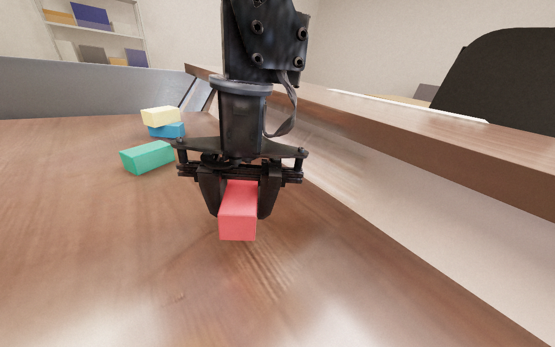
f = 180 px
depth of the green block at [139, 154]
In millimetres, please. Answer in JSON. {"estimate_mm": 242}
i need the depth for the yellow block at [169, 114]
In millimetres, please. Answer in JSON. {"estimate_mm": 350}
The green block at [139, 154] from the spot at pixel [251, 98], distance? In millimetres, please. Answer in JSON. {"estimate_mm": 219}
